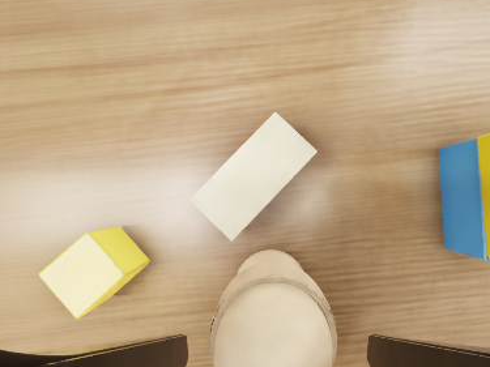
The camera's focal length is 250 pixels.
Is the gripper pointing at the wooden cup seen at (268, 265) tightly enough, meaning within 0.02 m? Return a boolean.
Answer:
false
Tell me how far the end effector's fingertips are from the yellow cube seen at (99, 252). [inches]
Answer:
about 3.7 in
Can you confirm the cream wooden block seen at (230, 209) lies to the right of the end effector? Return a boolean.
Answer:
false
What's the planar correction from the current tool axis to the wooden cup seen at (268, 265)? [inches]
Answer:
left 0.1 in, up 1.2 in
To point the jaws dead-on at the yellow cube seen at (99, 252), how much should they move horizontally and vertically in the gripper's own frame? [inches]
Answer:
left 3.4 in, up 1.0 in
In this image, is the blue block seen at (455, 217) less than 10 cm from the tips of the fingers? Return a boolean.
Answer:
false
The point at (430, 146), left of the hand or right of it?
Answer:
right
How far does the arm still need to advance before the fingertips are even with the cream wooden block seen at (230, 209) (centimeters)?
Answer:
about 3.2 cm
